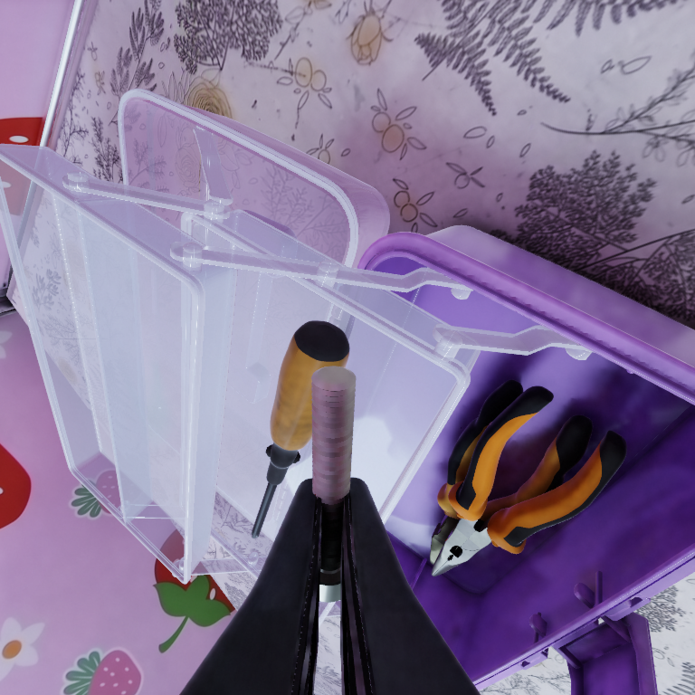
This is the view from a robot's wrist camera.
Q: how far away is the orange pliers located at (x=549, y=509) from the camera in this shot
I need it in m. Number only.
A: 0.204
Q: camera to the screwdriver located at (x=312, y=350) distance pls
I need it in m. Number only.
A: 0.161
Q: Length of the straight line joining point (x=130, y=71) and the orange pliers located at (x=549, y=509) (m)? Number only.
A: 0.370
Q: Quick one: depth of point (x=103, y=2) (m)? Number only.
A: 0.266
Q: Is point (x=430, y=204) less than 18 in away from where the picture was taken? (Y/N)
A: Y.
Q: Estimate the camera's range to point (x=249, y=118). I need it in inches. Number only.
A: 9.6
